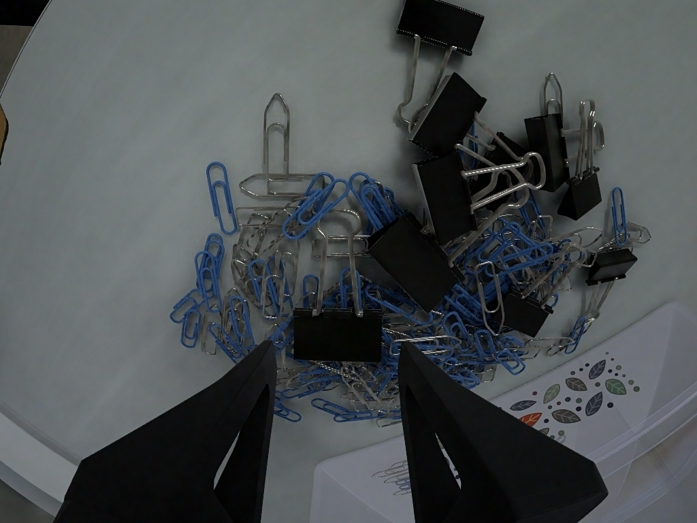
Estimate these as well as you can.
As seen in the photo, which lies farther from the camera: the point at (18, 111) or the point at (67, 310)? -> the point at (67, 310)
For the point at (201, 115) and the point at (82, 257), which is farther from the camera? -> the point at (82, 257)
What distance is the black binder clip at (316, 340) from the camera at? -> 126mm
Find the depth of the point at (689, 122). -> 105mm
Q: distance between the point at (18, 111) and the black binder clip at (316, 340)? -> 166mm
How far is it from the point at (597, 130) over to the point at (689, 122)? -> 71mm
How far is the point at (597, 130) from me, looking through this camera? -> 111mm
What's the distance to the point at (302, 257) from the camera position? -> 132mm
